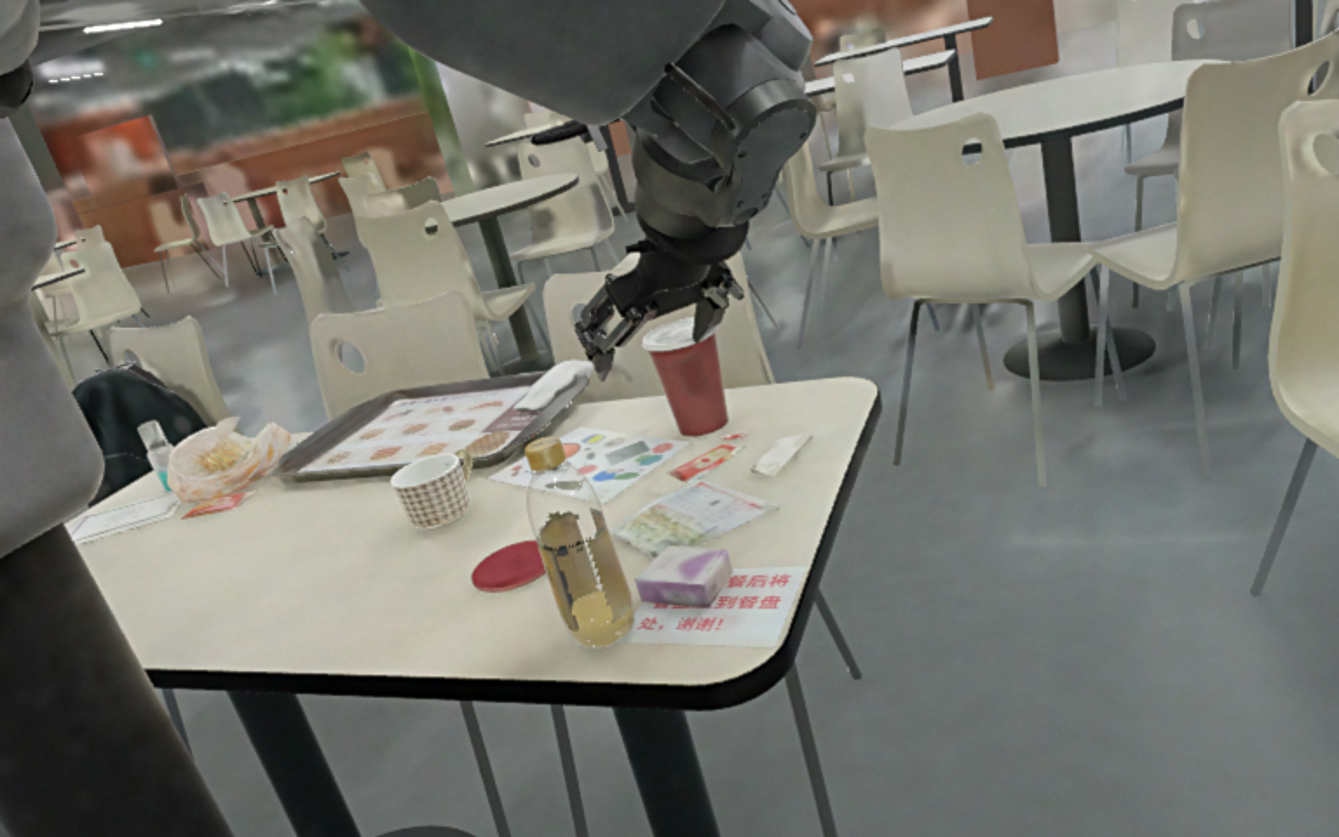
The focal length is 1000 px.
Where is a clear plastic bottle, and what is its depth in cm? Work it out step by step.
Pixel: (595, 623)
Endpoints: (544, 566), (613, 543)
Apparent size = √((613 - 544)² + (566 - 543)²) = 73 px
True size ≈ 5.8 cm
Distance = focal length × true size / apparent size = 1000 × 5.8 / 73 = 79.5 cm
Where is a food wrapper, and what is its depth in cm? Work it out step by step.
Pixel: (271, 449)
Endpoints: (169, 485), (283, 429)
Apparent size = √((283 - 169)² + (485 - 429)²) = 127 px
True size ≈ 17.9 cm
Distance = focal length × true size / apparent size = 1000 × 17.9 / 127 = 140.9 cm
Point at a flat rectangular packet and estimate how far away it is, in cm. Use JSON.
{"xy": [715, 515], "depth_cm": 97.8}
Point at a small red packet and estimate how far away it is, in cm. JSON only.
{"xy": [696, 471], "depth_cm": 108.4}
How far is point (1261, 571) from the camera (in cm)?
179.4
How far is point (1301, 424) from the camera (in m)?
1.516
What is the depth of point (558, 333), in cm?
164.4
